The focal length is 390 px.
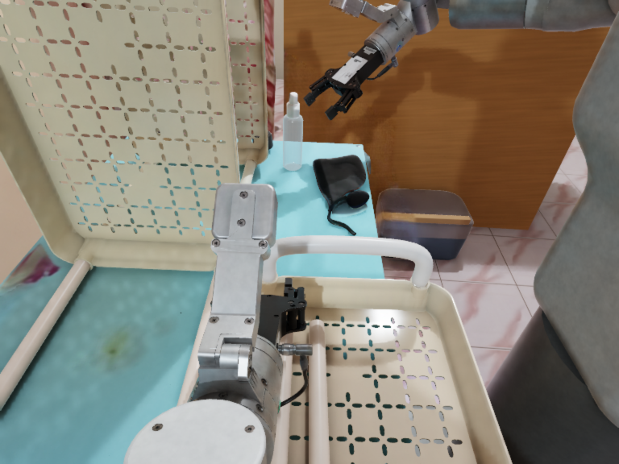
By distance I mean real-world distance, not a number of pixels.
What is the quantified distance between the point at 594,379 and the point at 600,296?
6.6 centimetres

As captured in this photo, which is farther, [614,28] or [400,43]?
[400,43]

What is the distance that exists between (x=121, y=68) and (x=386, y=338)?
41.5cm

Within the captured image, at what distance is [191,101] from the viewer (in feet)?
1.38

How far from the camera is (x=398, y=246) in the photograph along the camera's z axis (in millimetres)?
435

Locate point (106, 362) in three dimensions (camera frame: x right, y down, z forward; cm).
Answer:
(-22.6, 14.6, 43.2)

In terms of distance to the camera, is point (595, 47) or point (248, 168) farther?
point (595, 47)

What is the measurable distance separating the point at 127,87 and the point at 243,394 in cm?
34.7

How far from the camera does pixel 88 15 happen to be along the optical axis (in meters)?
0.37

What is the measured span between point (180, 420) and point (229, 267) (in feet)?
0.32

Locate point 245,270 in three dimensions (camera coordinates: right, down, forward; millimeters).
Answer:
(-41, 24, 248)

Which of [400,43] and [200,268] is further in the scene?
[400,43]

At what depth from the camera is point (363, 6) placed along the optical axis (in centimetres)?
63.6

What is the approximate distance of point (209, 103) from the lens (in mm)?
712

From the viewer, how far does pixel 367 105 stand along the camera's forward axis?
58.78 inches

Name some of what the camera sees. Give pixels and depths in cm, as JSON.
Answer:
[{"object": "beige plastic shelf tray", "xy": [471, 407], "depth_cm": 38.8}, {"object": "black pouch", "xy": [327, 174], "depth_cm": 72.6}, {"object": "white frame rod", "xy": [323, 450], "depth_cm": 34.8}, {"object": "clear spray bottle", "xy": [297, 123], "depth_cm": 69.7}]

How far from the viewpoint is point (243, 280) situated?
0.25 m

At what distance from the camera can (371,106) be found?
1496mm
